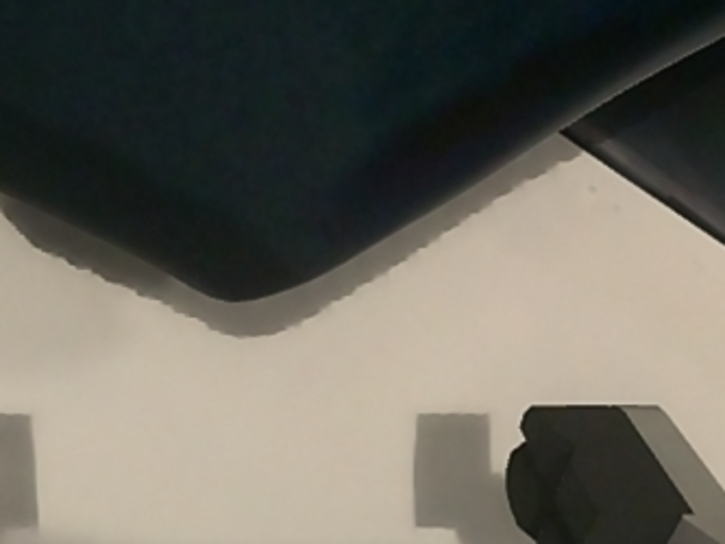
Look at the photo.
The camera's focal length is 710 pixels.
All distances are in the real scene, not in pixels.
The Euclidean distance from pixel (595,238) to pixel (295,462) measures 7.5 centimeters.
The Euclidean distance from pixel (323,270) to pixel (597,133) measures 7.7 centimeters.
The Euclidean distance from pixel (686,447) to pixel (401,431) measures 7.2 centimeters.
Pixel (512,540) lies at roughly 16.6 centimeters from the camera.
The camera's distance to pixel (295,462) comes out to 15.2 centimeters.
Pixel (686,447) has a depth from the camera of 8.9 centimeters.
